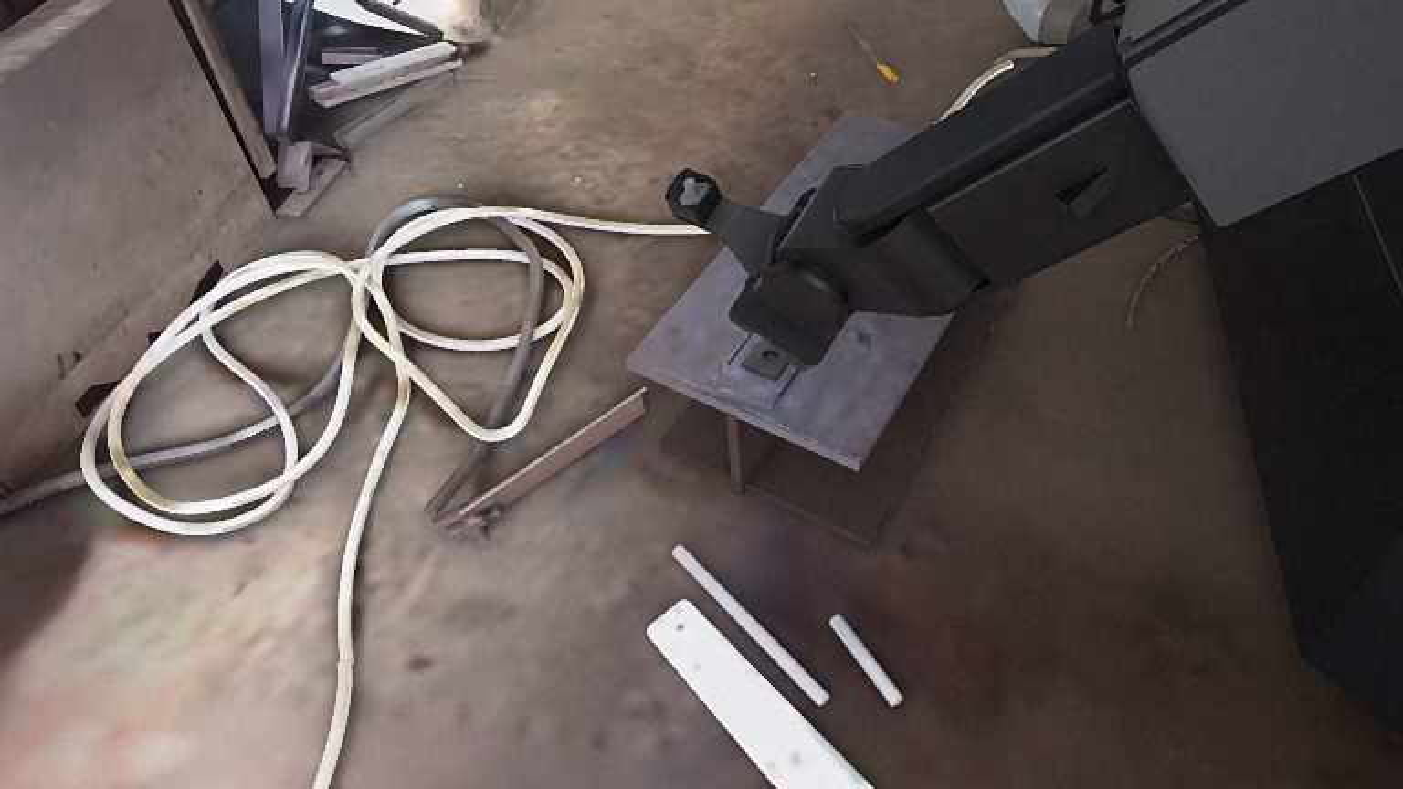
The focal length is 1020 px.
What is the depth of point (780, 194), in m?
0.90
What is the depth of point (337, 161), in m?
1.14
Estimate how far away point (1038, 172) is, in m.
0.44
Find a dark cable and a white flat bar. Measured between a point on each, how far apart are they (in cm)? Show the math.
Dark cable: pixel (510, 229), depth ≈ 103.6 cm
White flat bar: pixel (795, 742), depth ≈ 66.6 cm
Gap in the image plane ≈ 47.3 cm
Depth gap = 103.6 − 66.6 = 37.0 cm
Straight-line distance = √(gap in the image plane² + depth gap²) = √(47.3² + 37.0²) = 60.1 cm
